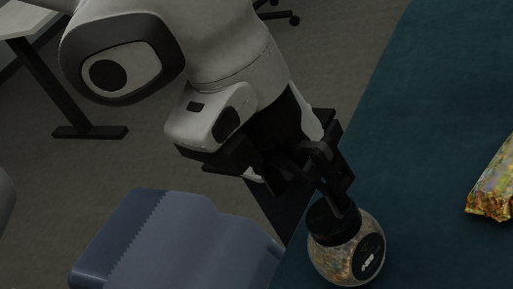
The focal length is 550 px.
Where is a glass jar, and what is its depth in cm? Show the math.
Position in the image: (340, 265)
Edge pixels: (316, 269), (384, 234)
Size in the image = √((384 - 316)² + (269 - 234)²) = 76 px
True size ≈ 9.3 cm
Distance = focal length × true size / size in the image = 550 × 9.3 / 76 = 67.3 cm
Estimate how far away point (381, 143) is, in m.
0.867
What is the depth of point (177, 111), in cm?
51.2
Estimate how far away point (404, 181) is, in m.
0.786
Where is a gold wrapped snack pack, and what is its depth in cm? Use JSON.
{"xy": [507, 174], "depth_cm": 68.1}
